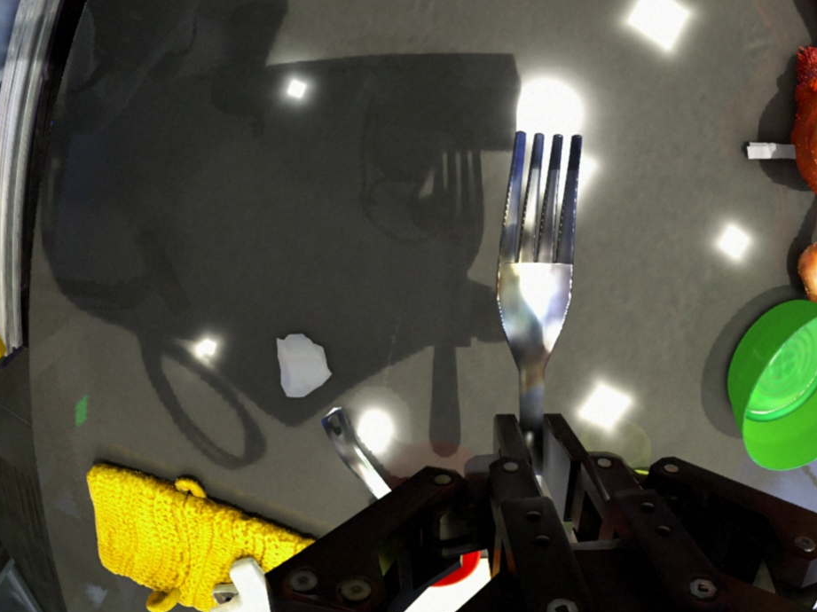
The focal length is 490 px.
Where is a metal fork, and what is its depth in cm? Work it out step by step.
Location: (538, 310)
Edges: (496, 306), (567, 311)
Size in the image = sqrt((567 - 496)^2 + (311 - 306)^2) = 71 px
Real size ≈ 2.4 cm
Depth = focal length * real size / size in the image = 490 * 2.4 / 71 = 16.6 cm
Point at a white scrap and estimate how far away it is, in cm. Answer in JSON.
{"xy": [303, 370], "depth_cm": 29.1}
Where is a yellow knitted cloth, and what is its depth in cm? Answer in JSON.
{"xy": [169, 532], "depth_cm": 34.4}
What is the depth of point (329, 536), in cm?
9.4
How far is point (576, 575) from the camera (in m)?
0.075
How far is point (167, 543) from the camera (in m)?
0.351
